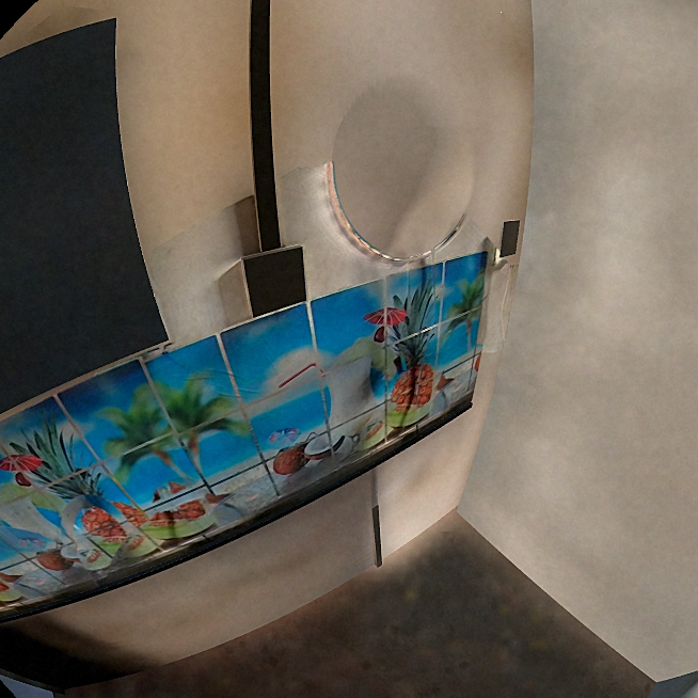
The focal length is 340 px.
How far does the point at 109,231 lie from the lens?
31.6cm

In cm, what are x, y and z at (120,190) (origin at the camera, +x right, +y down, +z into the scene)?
(-26.9, -18.5, 30.2)

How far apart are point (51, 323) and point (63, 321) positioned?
0.018 meters

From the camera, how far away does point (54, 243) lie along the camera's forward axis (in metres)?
0.280

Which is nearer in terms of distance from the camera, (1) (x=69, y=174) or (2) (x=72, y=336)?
(1) (x=69, y=174)

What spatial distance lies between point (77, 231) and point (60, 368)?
182mm

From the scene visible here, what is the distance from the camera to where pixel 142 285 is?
0.369 m

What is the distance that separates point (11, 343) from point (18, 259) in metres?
0.109

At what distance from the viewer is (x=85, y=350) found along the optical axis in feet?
1.162

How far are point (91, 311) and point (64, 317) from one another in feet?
0.129

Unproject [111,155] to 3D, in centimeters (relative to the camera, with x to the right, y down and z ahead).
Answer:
(-27.5, -22.1, 27.6)

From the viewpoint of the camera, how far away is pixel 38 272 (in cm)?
27.9

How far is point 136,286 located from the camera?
0.365m

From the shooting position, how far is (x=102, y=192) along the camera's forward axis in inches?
11.46

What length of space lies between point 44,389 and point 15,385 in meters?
0.048

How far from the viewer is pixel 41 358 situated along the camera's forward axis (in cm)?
31.6

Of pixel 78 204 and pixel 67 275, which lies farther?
pixel 67 275

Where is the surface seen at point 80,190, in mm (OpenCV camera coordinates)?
(-311, -183, 273)

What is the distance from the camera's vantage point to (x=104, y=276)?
0.335 m

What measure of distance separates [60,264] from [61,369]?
14.2cm

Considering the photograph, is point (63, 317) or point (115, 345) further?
point (115, 345)
